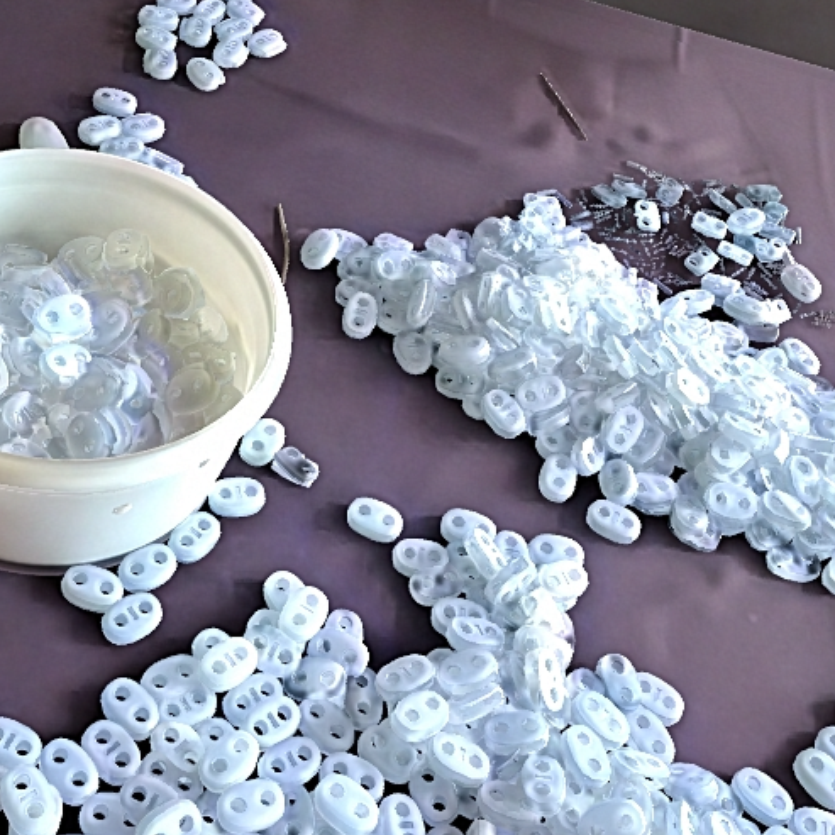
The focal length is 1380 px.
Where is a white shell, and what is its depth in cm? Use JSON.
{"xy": [236, 493], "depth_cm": 54.6}
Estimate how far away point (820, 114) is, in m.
0.855
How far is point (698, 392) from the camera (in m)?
0.612
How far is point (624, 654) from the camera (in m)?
0.536
